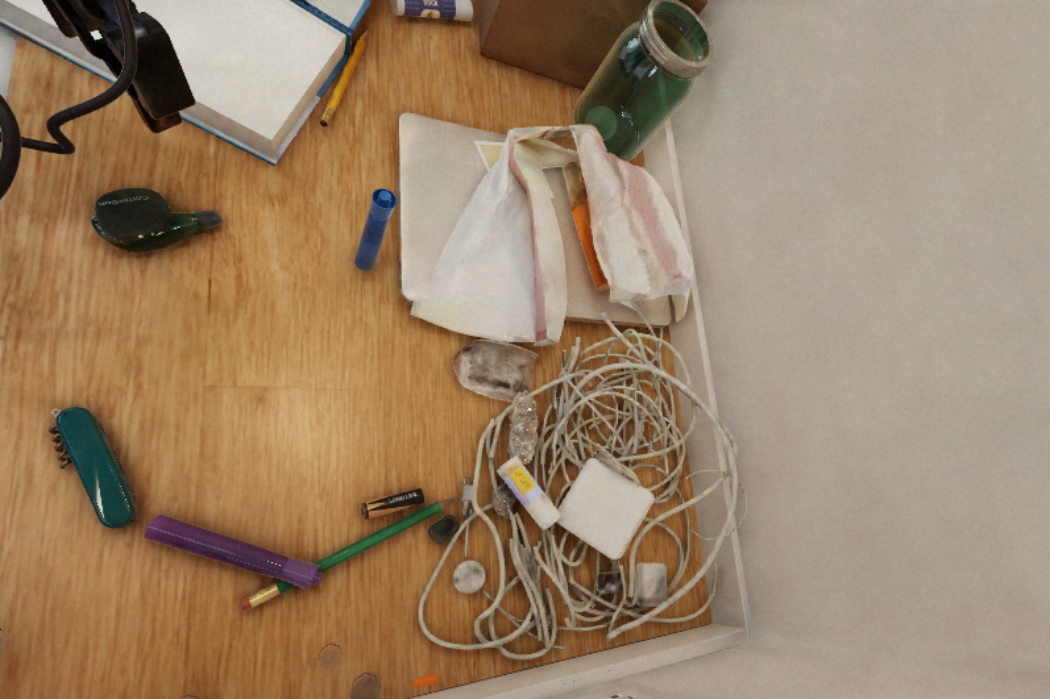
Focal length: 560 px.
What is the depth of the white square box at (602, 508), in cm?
52.4
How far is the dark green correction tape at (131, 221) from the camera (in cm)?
47.2
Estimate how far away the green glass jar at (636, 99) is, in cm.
63.2
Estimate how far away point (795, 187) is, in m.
0.532
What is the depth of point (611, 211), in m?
0.604
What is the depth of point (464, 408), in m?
0.538
